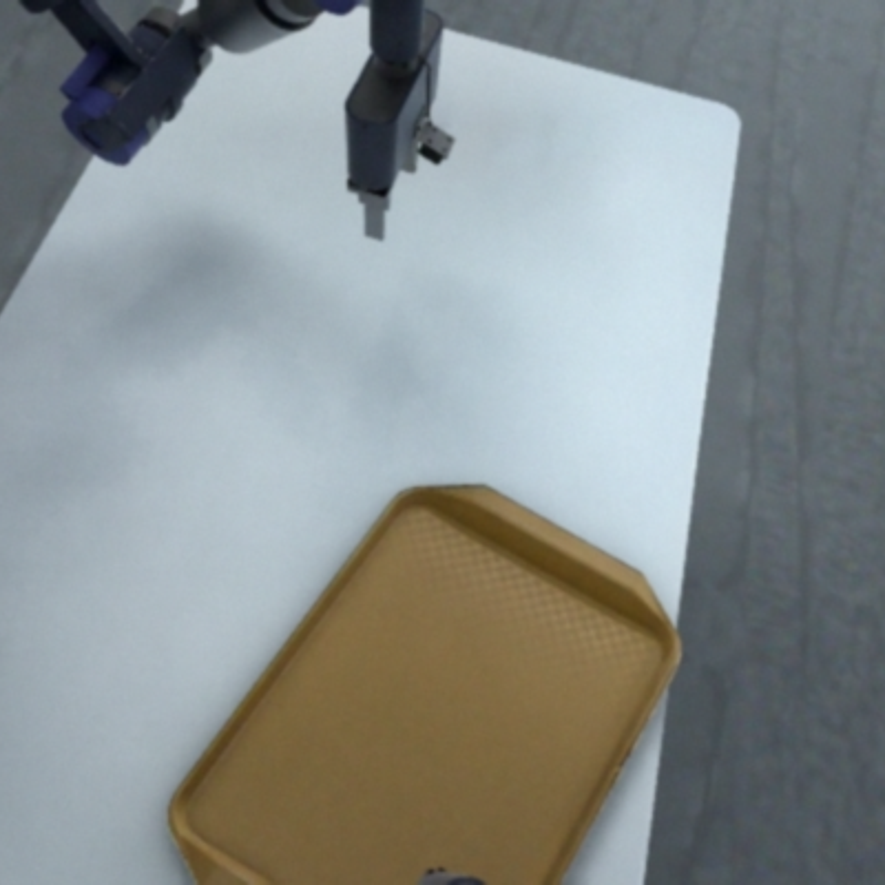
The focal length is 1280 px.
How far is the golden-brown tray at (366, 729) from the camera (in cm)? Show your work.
Physical span ~ 31.2 cm
Opposite edges: (281, 650), (592, 825)
Apparent span = sqrt((592 - 281)**2 + (825 - 650)**2) = 357 px
Depth = focal length * physical span / apparent span = 1280 * 31.2 / 357 = 111.9 cm
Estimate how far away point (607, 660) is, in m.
1.176
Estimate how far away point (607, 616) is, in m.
1.199
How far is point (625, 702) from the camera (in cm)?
115.8
